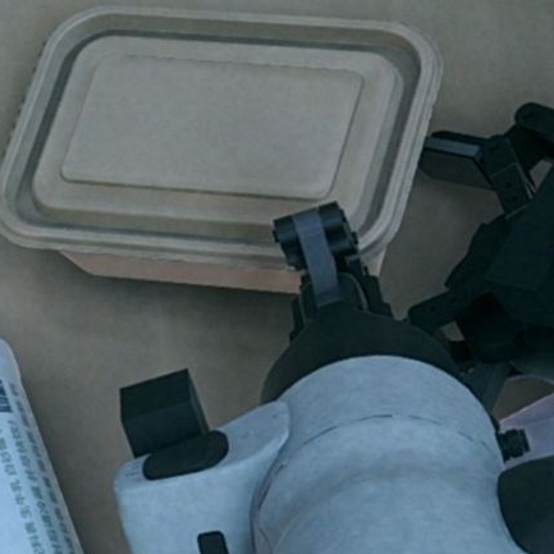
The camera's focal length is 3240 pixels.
### Along the camera's depth axis, how much farther is point (174, 184) than point (143, 448) in m? Tell me briefly.
0.20 meters, approximately.

### Now find how far point (68, 83) is from point (49, 525). In m, please. Tell me briefly.
About 0.20 meters apart.

### Find the depth of point (349, 389). In m, please. Answer in a sentence.
Point (349, 389) sits about 1.08 meters away.

